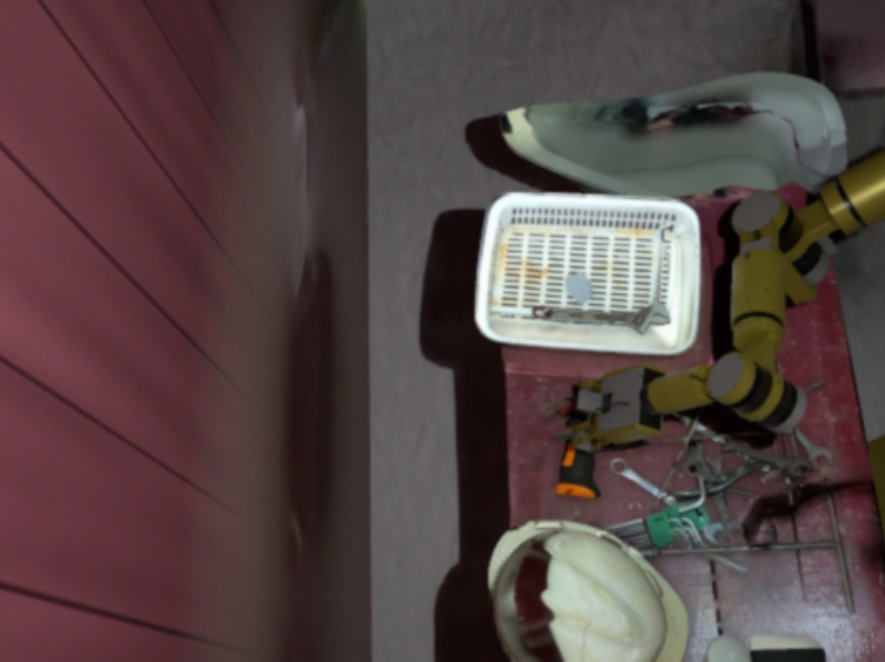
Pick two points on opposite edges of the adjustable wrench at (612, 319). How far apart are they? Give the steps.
Actual span: about 18.3 cm
Opposite edges: (551, 320), (670, 319)
Span in pixels = sqrt((670 - 551)^2 + (320 - 319)^2) = 119 px
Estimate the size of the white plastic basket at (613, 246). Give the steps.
Actual span: about 33.4 cm
Opposite edges: (478, 267), (700, 279)
Span in pixels = sqrt((700 - 478)^2 + (279 - 267)^2) = 222 px
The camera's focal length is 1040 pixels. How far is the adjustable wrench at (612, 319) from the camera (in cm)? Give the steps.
Depth = focal length * actual span / span in pixels = 1040 * 18.3 / 119 = 159.9 cm
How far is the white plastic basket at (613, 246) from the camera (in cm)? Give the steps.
Depth = focal length * actual span / span in pixels = 1040 * 33.4 / 222 = 156.5 cm
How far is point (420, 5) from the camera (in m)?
3.200
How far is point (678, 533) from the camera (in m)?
1.497
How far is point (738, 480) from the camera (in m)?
1.501
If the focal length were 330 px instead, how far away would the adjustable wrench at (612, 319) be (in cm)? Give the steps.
Depth = focal length * actual span / span in pixels = 330 * 18.3 / 119 = 50.7 cm
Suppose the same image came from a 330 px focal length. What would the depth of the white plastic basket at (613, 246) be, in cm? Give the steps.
Depth = focal length * actual span / span in pixels = 330 * 33.4 / 222 = 49.6 cm
